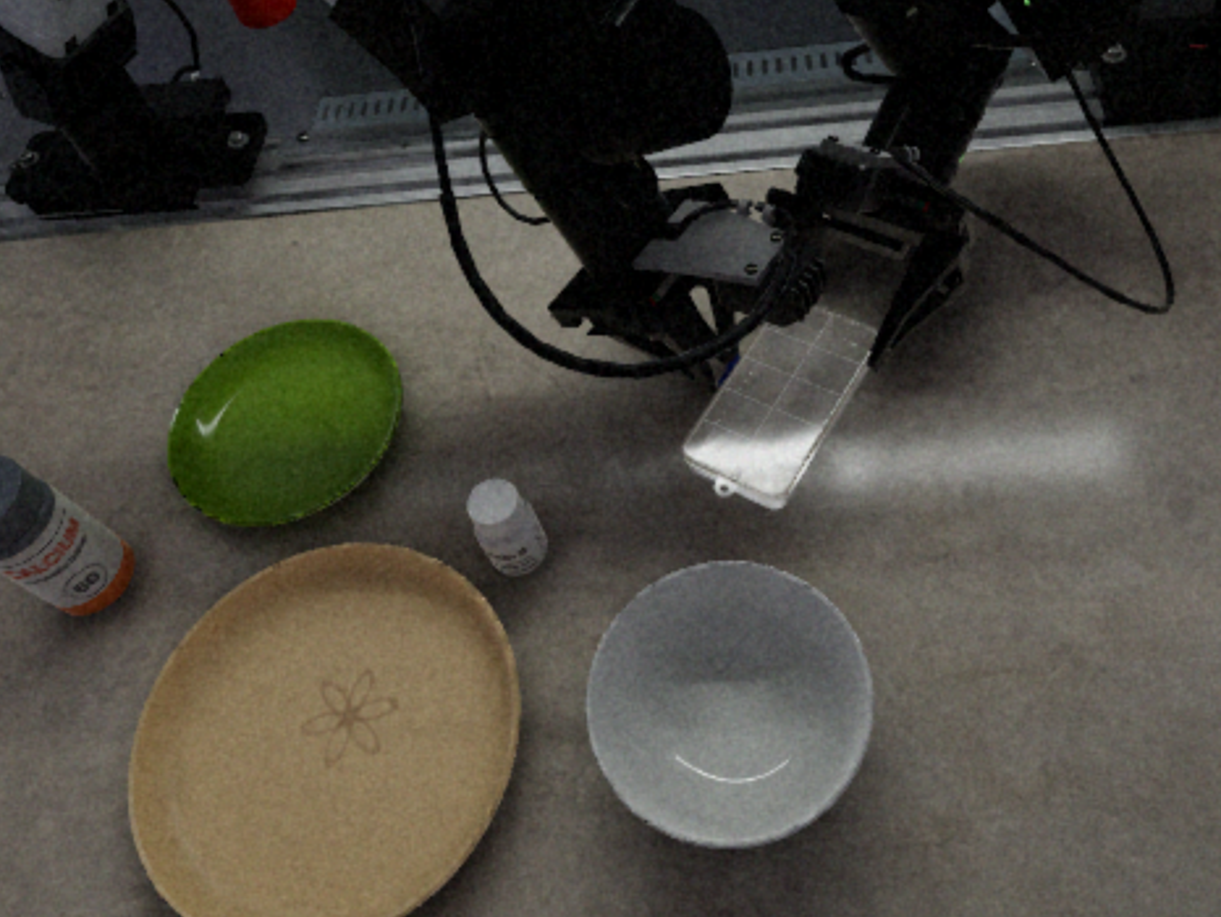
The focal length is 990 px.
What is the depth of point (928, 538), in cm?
53.3
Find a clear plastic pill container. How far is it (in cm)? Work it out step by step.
Location: (753, 412)
Edge pixels: (723, 366), (830, 430)
Size in the image = √((830 - 723)² + (430 - 366)²) = 125 px
Physical size ≈ 7.4 cm
Distance = focal length × physical size / size in the image = 990 × 7.4 / 125 = 58.6 cm
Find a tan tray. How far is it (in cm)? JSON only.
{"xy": [355, 695], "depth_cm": 53.0}
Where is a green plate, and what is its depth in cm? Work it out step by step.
Location: (226, 449)
Edge pixels: (196, 510), (372, 335)
Size in the image = √((372 - 196)² + (510 - 335)²) = 248 px
Physical size ≈ 15.2 cm
Distance = focal length × physical size / size in the image = 990 × 15.2 / 248 = 60.7 cm
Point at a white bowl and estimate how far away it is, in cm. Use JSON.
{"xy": [740, 674], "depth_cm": 50.1}
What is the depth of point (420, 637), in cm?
54.2
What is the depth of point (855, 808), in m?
0.468
